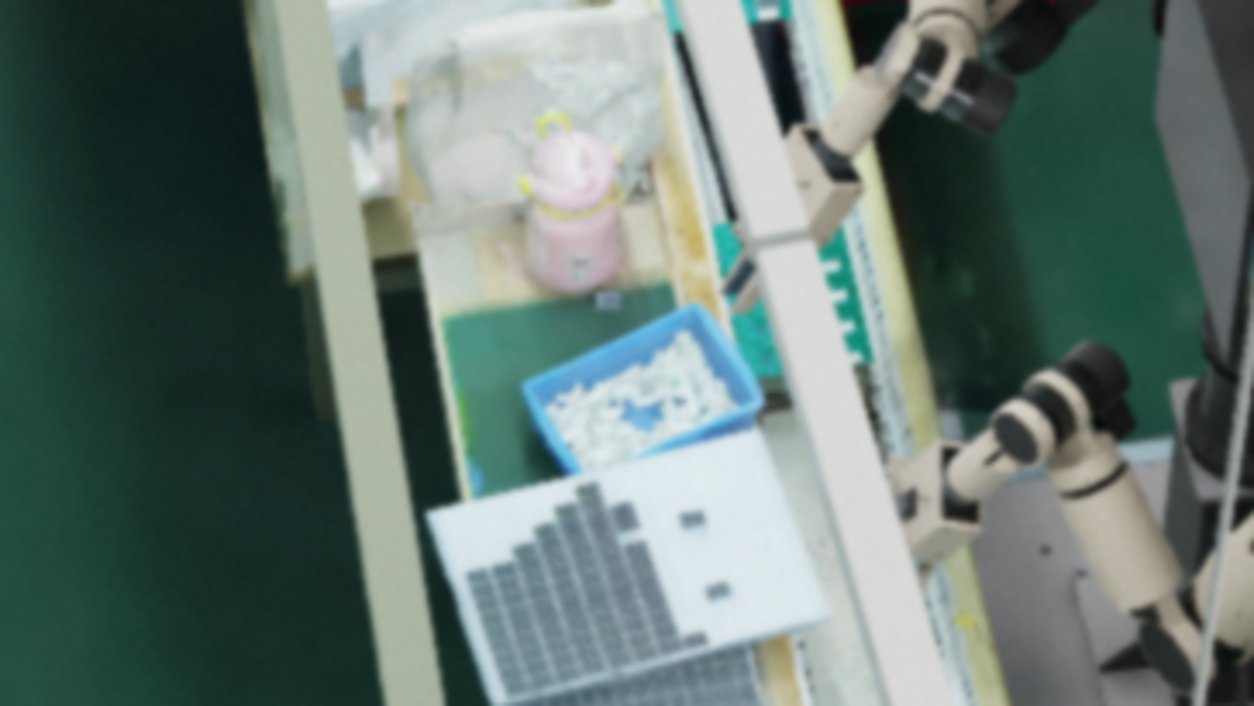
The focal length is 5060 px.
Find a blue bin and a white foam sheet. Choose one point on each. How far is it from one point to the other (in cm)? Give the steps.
Blue bin: pixel (663, 328), depth ≈ 475.2 cm
White foam sheet: pixel (745, 518), depth ≈ 459.6 cm
Difference in the image plane ≈ 18.5 cm
Depth difference = 475.2 − 459.6 = 15.6 cm
Total distance = √(difference in the image plane² + depth difference²) = √(18.5² + 15.6²) = 24.2 cm
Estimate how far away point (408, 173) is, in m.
4.989
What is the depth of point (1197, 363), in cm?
567.5
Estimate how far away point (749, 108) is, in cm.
405.8
